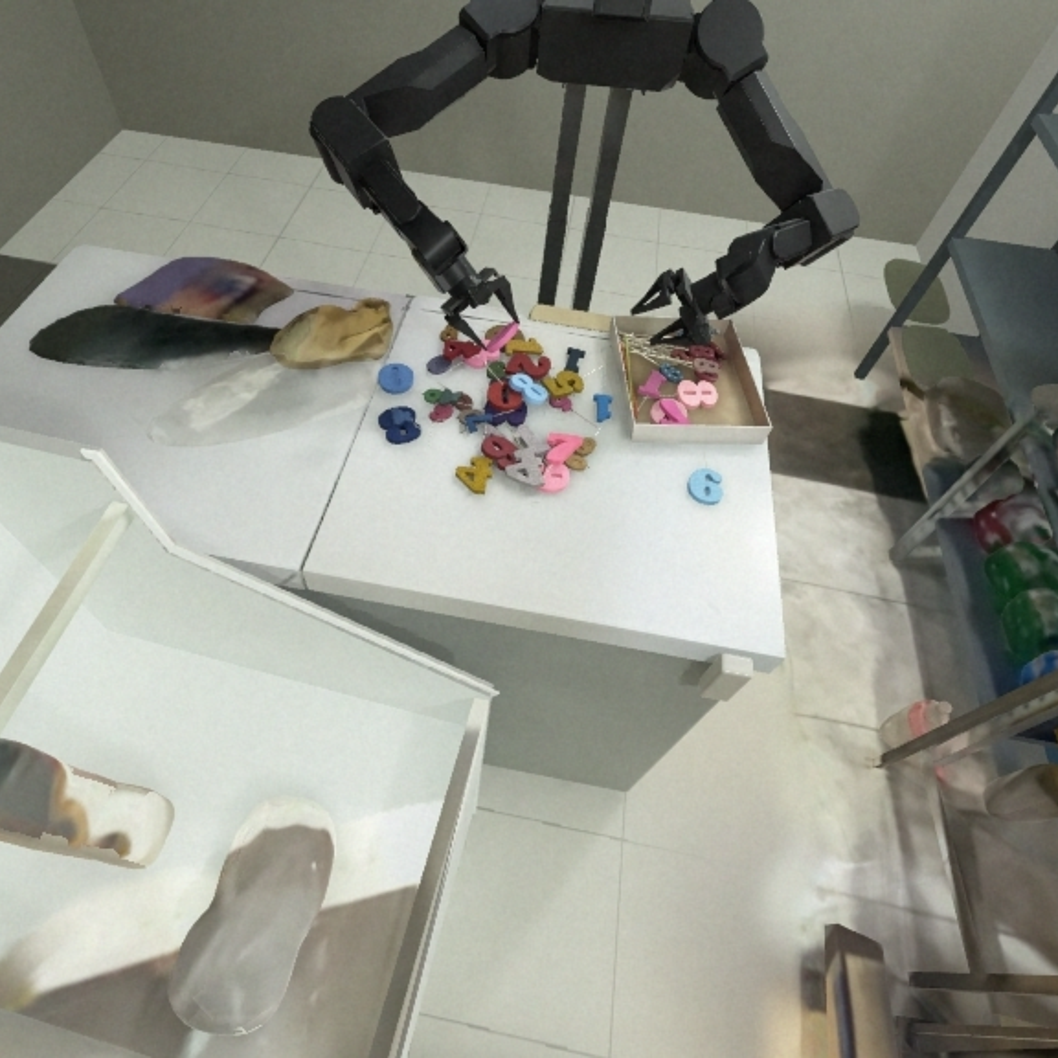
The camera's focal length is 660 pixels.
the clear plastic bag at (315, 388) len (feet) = 1.4
